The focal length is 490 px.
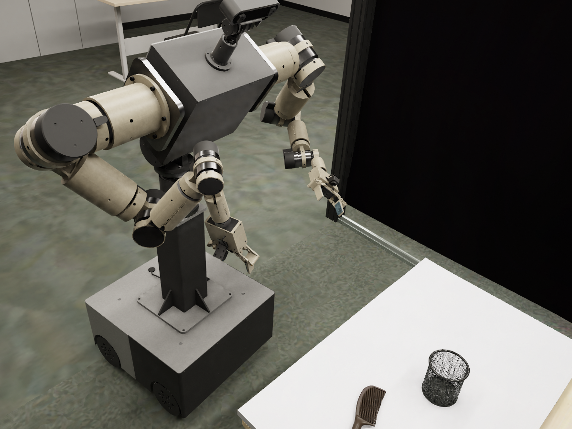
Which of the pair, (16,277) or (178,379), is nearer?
(178,379)

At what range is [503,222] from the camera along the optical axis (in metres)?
2.17

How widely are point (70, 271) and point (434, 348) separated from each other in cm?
179.2

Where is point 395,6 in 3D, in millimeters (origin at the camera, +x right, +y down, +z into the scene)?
(482, -911, 2164)

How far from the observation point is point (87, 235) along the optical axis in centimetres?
260.5

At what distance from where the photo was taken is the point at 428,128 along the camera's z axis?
2276 mm

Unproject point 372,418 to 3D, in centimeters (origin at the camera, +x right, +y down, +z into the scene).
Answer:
(19.2, 45.2, 109.2)

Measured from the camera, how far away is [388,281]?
8.004 feet

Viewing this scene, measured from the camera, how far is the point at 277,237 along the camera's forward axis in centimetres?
268.8

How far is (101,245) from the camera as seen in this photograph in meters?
2.54

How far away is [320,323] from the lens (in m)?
2.18

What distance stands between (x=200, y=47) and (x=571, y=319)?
1.89m

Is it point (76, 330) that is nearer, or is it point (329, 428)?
point (329, 428)

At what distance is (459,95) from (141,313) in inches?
61.81

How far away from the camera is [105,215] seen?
2768 mm

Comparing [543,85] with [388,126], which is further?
[388,126]

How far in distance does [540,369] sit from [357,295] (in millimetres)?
1139

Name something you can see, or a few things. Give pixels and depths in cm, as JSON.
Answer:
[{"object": "black mesh pen cup", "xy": [446, 397], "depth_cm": 115.5}, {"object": "dark brown comb", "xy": [372, 403], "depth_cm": 112.4}]
